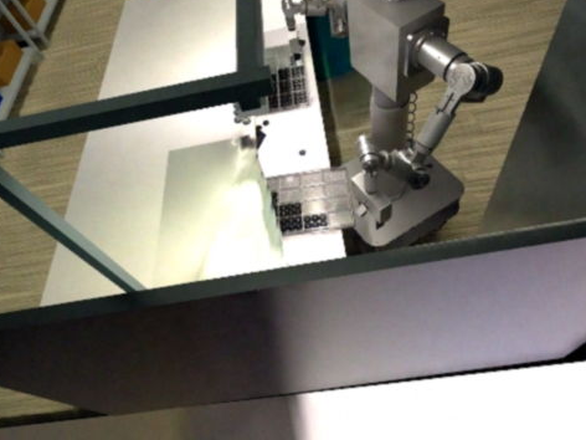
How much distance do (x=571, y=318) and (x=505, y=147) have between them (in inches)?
59.87

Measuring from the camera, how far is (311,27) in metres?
3.73

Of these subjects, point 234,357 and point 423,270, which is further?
point 234,357

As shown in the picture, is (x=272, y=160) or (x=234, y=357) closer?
(x=234, y=357)

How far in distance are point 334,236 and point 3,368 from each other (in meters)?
1.23

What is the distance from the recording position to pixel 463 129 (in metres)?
2.81

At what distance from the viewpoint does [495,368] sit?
2.00 m

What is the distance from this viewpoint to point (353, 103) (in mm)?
3128

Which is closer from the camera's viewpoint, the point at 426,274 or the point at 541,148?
the point at 426,274

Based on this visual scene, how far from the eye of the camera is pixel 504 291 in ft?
3.87

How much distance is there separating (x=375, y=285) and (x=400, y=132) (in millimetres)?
893

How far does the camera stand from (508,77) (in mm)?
2994

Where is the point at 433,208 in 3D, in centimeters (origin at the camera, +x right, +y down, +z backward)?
(70.1, -5.8, -204.7)

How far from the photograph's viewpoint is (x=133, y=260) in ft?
4.15

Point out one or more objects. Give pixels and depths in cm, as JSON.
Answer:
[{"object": "clear tray", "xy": [309, 199], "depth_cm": 169.5}]

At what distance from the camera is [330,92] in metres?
3.24

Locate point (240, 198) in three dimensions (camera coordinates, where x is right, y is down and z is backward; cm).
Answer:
(-17.0, -7.0, -131.6)

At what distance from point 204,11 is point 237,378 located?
171.3 centimetres
